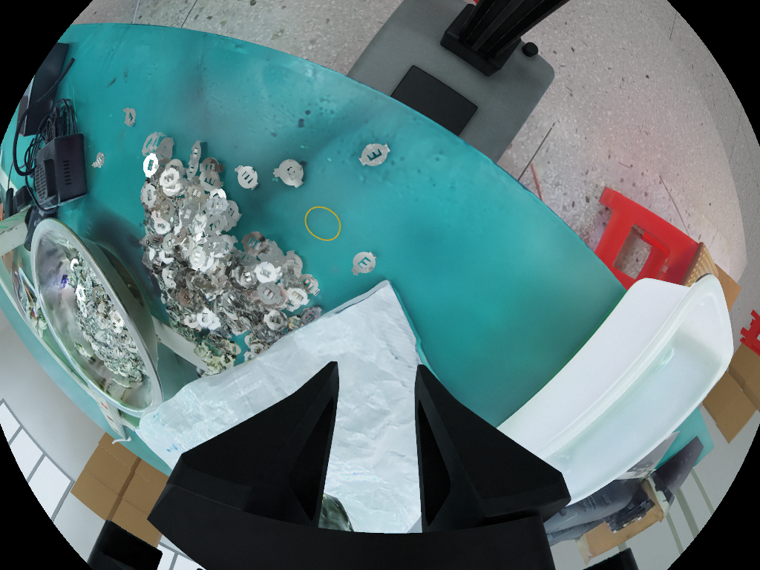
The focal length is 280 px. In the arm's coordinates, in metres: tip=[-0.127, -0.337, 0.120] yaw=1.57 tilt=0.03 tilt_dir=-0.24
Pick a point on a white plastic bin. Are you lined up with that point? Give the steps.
White plastic bin: pixel (645, 335)
Spot straight below the gripper: (384, 265)
Error right in the image ≈ 0.231 m
Error up in the image ≈ -0.023 m
Image right, in the arm's axes = (cos(yaw), sin(yaw)) = (cos(1.57), sin(1.57)) = (0.001, 1.000)
Image up, in the arm's axes = (-sin(yaw), cos(yaw)) = (-1.000, 0.001)
Move = error right × image right + error up × image up = 0.231 × (0.001, 1.000) + (-0.023) × (-1.000, 0.001) = (0.023, 0.231) m
Goal = tip + move = (-0.127, -0.337) + (0.023, 0.231) = (-0.104, -0.106) m
Distance to move = √(0.023² + 0.231²) = 0.232 m
Lined up (within 0.02 m)? 0.232 ≥ 0.02, so no
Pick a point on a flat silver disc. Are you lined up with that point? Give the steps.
Flat silver disc: pixel (364, 162)
Spot straight below the gripper: (384, 265)
Error right in the image ≈ -0.016 m
Error up in the image ≈ 0.079 m
Image right, in the arm's axes = (cos(yaw), sin(yaw)) = (cos(1.57), sin(1.57)) = (0.001, 1.000)
Image up, in the arm's axes = (-sin(yaw), cos(yaw)) = (-1.000, 0.001)
Move = error right × image right + error up × image up = -0.016 × (0.001, 1.000) + 0.079 × (-1.000, 0.001) = (-0.079, -0.016) m
Goal = tip + move = (-0.127, -0.337) + (-0.079, -0.016) = (-0.206, -0.353) m
Distance to move = √((-0.079)² + (-0.016)²) = 0.081 m
Lined up (within 0.02 m)? 0.081 ≥ 0.02, so no
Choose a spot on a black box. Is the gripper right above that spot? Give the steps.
Black box: pixel (79, 186)
Spot straight below the gripper: (384, 265)
Error right in the image ≈ -0.352 m
Error up in the image ≈ 0.101 m
Image right, in the arm's axes = (cos(yaw), sin(yaw)) = (cos(1.57), sin(1.57)) = (0.001, 1.000)
Image up, in the arm's axes = (-sin(yaw), cos(yaw)) = (-1.000, 0.001)
Move = error right × image right + error up × image up = -0.352 × (0.001, 1.000) + 0.101 × (-1.000, 0.001) = (-0.101, -0.352) m
Goal = tip + move = (-0.127, -0.337) + (-0.101, -0.352) = (-0.228, -0.689) m
Distance to move = √((-0.101)² + (-0.352)²) = 0.366 m
Lined up (within 0.02 m)? 0.366 ≥ 0.02, so no
